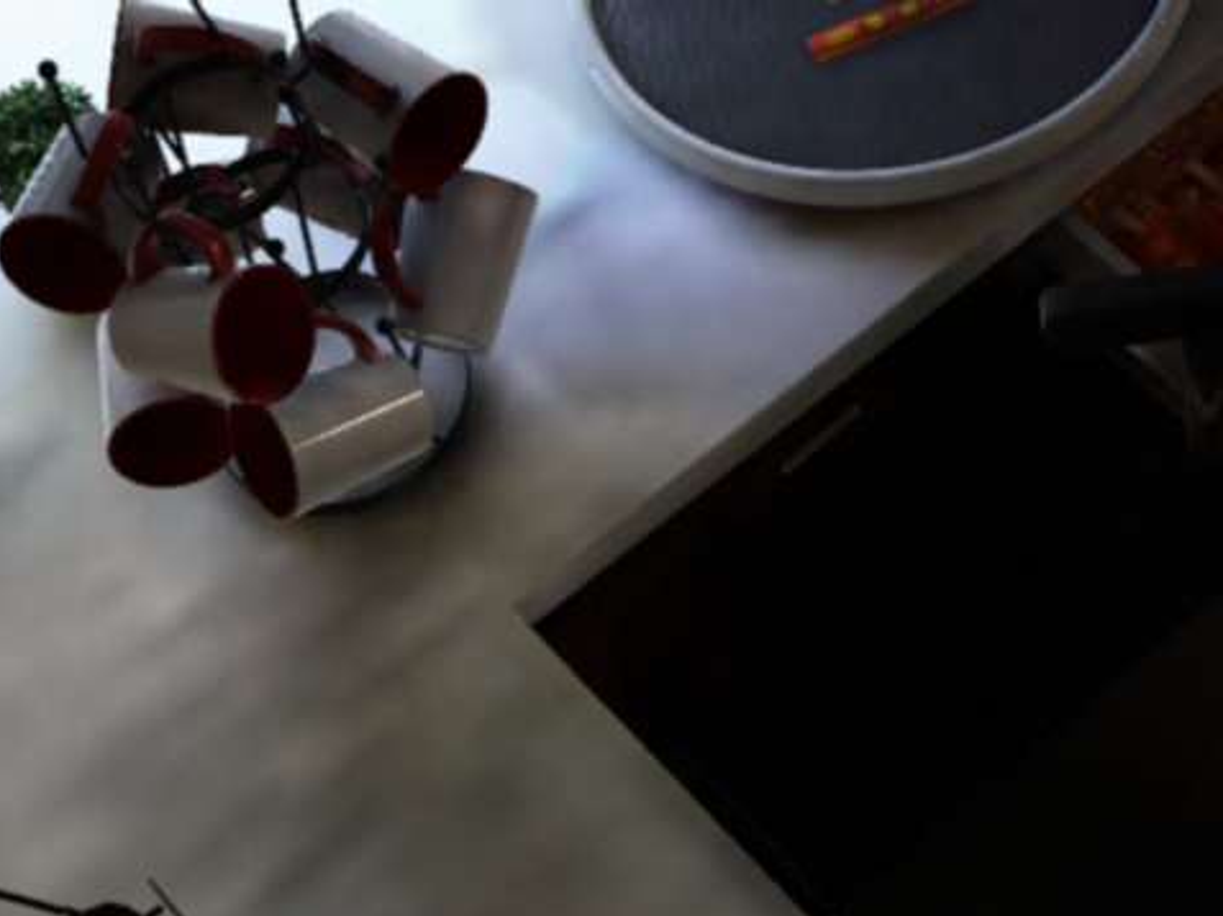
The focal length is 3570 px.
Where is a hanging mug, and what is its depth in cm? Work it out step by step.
Pixel: (319, 460)
Edges: (233, 450), (409, 362)
Size in the image = sqrt((409 - 233)^2 + (450 - 362)^2) = 197 px
Real size: about 12.9 cm
Depth = focal length * real size / size in the image = 3570 * 12.9 / 197 = 233.8 cm
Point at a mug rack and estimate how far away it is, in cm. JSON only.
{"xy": [234, 170], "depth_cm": 238.0}
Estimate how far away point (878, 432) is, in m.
2.542
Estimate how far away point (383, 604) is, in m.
2.400
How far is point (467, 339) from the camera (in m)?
2.328
